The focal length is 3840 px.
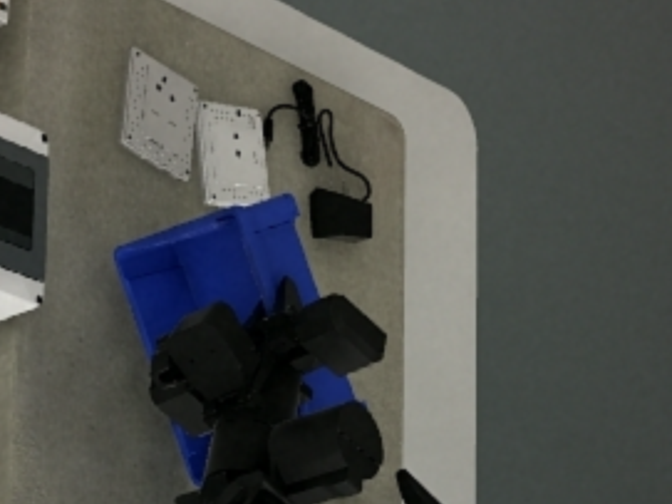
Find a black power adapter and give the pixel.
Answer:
(348, 219)

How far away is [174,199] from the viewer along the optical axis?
3.08 m

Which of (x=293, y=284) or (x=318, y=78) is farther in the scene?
(x=318, y=78)

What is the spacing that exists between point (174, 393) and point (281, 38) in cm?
59.0

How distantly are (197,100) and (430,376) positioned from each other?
1.448 feet

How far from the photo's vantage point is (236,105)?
124.72 inches

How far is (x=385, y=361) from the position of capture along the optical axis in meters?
3.28

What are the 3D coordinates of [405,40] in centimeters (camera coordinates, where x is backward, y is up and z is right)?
(-476.7, 26.2, 8.6)

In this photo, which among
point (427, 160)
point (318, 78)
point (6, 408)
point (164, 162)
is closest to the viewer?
point (6, 408)

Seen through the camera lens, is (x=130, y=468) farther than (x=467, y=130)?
No

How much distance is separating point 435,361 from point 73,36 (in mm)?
599

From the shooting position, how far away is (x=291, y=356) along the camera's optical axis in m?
2.80

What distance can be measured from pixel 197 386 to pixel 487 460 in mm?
1997

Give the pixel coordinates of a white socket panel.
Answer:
(150,127)

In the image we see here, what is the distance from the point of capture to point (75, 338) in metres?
2.94

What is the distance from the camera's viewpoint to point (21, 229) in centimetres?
285.2

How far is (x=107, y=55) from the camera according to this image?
9.964 feet

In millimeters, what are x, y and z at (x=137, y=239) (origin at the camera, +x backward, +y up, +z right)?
(-2925, 9, -151)

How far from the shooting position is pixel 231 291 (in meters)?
2.95
